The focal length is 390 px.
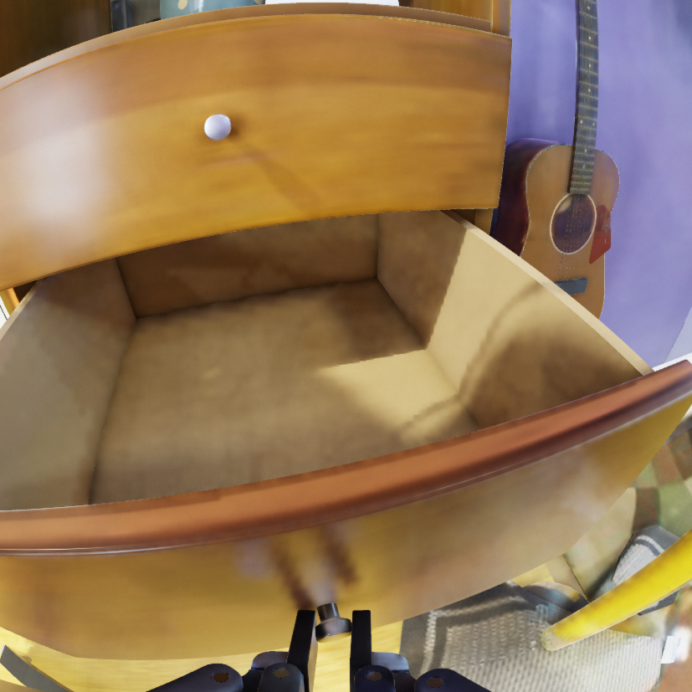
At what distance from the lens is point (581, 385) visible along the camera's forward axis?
17.0 cm

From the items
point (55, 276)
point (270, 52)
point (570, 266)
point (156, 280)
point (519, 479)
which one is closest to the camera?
point (519, 479)

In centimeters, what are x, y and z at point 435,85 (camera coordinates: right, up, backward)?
(5.1, 15.3, -18.6)

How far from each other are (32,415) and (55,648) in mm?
149

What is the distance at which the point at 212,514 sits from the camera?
0.082m

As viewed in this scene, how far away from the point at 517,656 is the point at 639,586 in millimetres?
464

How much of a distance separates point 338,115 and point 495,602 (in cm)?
106.1

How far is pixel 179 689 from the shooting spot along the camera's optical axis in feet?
0.228

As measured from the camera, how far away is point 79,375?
26.5 cm

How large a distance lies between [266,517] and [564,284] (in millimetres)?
753

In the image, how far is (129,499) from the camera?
238mm

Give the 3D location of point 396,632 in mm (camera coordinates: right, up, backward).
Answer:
(124, -718, -779)

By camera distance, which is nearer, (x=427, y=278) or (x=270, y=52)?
(x=270, y=52)

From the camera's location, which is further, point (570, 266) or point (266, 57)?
point (570, 266)

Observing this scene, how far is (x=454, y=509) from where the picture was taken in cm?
9.6

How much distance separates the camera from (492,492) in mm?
97

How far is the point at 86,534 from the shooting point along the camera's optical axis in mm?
74
